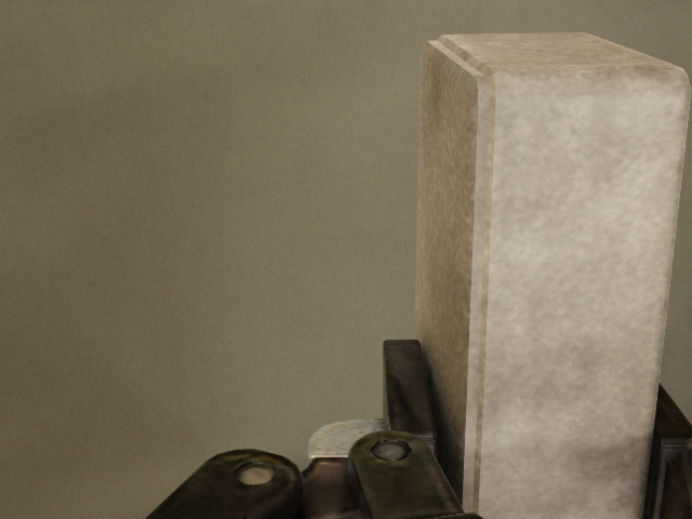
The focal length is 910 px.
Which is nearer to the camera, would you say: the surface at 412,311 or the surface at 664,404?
the surface at 664,404
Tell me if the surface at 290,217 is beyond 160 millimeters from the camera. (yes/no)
yes
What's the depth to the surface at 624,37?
about 300 millimeters
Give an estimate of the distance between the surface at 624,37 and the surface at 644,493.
about 203 millimeters
